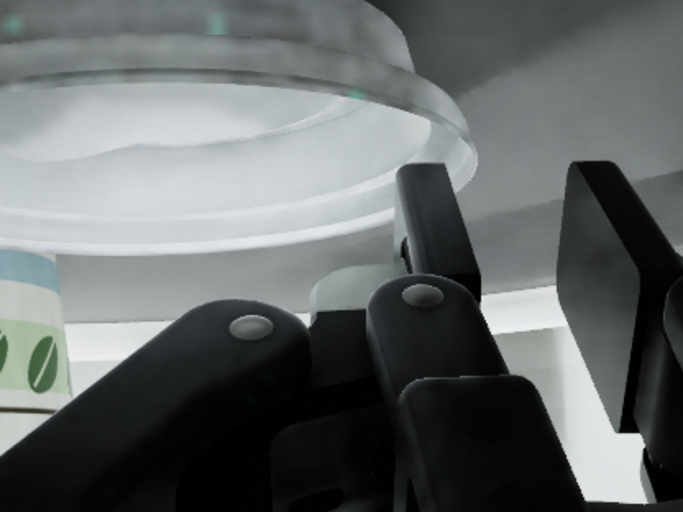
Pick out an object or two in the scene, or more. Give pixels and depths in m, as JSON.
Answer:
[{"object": "white cup lid", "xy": [210, 92], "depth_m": 0.179}]

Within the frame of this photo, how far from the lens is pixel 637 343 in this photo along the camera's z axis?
13.8 centimetres

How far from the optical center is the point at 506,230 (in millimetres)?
303

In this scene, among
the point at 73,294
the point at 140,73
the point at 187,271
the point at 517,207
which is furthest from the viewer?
the point at 73,294

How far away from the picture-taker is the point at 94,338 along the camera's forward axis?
425 mm

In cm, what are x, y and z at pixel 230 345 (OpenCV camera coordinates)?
(-1.1, 0.9, 11.6)

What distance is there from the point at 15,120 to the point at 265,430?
7.3cm

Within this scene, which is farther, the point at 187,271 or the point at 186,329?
the point at 187,271

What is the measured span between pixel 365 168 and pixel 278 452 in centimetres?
8.6

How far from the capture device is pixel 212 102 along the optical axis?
18.3cm

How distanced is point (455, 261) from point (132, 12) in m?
0.047

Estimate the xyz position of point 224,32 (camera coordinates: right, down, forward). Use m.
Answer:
(-0.013, -0.026, 0.136)

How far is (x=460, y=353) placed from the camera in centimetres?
11.4

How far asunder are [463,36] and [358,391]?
0.226 feet

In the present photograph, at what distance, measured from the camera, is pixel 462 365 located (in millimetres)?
113

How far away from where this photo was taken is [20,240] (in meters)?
0.204

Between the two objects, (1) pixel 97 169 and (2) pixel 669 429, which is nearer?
(2) pixel 669 429

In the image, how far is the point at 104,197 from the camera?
20.8 cm
